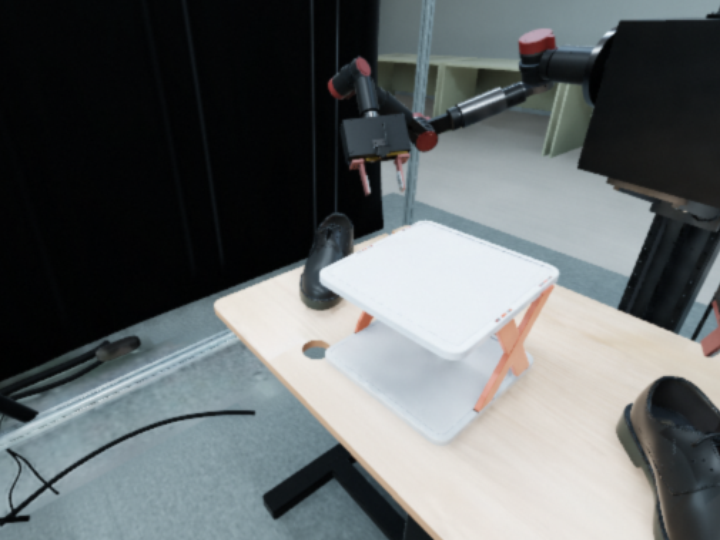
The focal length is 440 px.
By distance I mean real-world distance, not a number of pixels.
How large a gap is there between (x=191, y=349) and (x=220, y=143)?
2.902ft

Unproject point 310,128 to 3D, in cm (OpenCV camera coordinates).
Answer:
(-25.6, -67.9, 207.0)

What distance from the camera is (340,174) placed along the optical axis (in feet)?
7.83

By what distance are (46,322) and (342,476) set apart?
1.26 meters

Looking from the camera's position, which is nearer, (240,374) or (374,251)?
(374,251)

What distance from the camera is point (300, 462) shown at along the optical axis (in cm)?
137.1

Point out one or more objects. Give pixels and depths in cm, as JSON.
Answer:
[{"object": "black shoe", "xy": [702, 446], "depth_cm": 49.7}]

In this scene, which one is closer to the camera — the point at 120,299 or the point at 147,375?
the point at 147,375

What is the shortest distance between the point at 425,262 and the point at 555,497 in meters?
0.33

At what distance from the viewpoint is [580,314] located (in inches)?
34.22

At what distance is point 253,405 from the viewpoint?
1.55m

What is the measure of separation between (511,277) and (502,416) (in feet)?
0.64

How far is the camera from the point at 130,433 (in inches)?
54.61

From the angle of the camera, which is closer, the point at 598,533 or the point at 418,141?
the point at 598,533

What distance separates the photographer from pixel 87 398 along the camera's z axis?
4.765ft

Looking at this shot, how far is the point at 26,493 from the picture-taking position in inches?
47.04

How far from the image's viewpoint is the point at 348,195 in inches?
96.90

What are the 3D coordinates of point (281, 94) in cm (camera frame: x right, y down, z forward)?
(-37.1, -80.0, 194.4)
